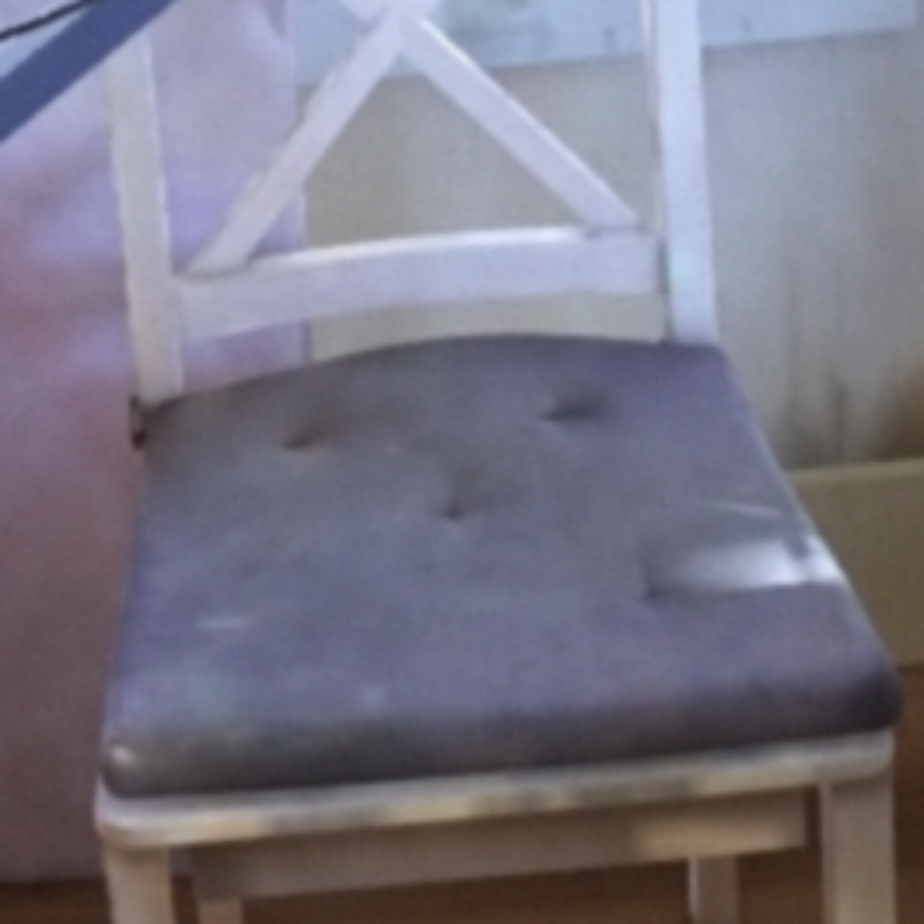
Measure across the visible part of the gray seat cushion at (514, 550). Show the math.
Physical size: about 39.7 cm
Endpoints: (123, 586), (811, 524)
Size in pixels = sqrt((811 - 123)^2 + (586 - 524)^2) = 691 px
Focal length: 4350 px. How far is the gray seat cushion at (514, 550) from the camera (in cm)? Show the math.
Depth = focal length * physical size / size in pixels = 4350 * 39.7 / 691 = 249.9 cm
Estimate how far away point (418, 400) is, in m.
2.63
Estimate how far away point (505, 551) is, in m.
2.49
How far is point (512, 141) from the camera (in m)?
2.67
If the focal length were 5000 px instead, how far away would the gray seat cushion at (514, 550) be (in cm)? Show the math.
Depth = focal length * physical size / size in pixels = 5000 * 39.7 / 691 = 287.3 cm
